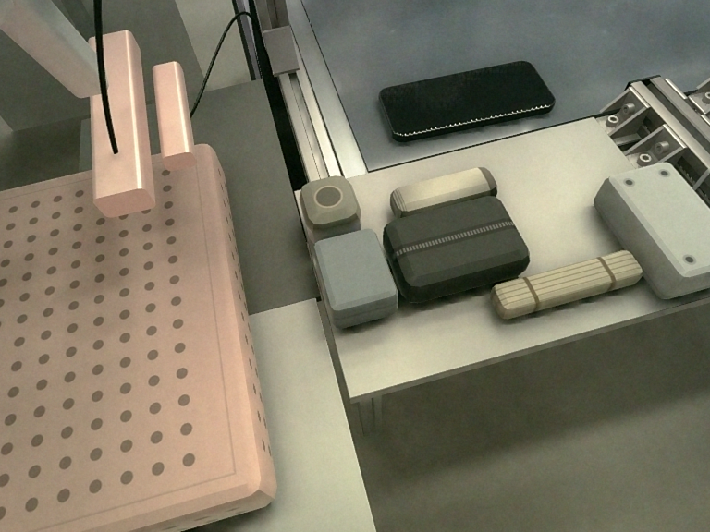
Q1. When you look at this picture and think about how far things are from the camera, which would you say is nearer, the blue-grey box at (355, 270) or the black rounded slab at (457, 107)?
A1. That's the blue-grey box.

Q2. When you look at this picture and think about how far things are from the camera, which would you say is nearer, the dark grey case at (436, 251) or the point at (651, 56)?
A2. That's the dark grey case at (436, 251).

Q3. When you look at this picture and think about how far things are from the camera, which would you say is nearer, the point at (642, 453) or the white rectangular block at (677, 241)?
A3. That's the white rectangular block at (677, 241).

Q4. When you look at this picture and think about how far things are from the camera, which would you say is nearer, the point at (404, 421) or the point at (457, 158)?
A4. That's the point at (457, 158).

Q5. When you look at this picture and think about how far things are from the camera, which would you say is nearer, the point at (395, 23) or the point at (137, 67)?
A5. That's the point at (137, 67).

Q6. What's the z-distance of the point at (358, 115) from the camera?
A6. About 46.0 cm.

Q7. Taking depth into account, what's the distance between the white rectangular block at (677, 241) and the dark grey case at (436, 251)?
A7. 15.9 cm or so.

